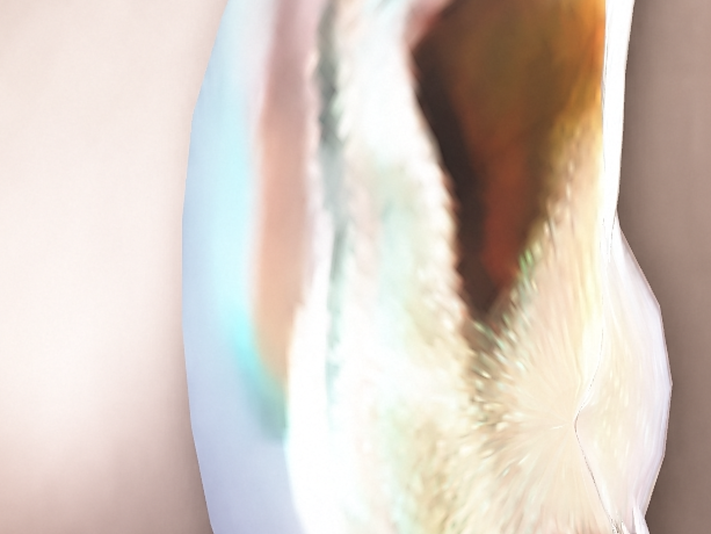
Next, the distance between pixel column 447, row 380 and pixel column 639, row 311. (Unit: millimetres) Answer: 19 mm.
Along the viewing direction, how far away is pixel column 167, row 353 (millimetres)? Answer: 129 mm.
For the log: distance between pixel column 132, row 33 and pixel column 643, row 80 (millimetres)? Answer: 61 mm.
